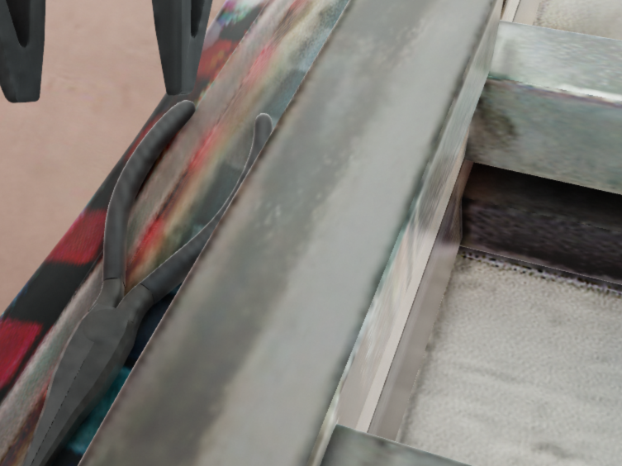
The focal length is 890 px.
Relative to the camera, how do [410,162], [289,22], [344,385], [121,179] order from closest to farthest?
[344,385] < [410,162] < [121,179] < [289,22]

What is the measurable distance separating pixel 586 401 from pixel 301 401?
5.59 inches

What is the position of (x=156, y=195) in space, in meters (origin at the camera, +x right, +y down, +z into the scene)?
(-0.051, -0.012, 0.294)

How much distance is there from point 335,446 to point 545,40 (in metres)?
0.158

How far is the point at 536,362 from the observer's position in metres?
0.253

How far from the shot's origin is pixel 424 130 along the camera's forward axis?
162 mm

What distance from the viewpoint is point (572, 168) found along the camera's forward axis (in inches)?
9.84

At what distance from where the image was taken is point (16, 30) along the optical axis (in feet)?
0.785

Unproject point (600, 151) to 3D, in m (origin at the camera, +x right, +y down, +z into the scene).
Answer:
(0.076, -0.022, 0.243)

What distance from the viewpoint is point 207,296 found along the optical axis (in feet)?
0.448

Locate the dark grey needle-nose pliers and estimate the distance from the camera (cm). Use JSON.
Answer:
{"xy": [87, 381], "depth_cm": 24.0}

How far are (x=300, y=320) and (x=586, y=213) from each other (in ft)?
0.488

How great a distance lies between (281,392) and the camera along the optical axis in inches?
4.94

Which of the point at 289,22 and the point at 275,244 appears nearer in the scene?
the point at 275,244

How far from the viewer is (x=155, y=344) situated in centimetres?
13.0

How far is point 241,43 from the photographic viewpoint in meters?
0.350

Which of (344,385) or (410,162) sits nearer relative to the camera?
(344,385)

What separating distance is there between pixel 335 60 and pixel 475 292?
0.378ft
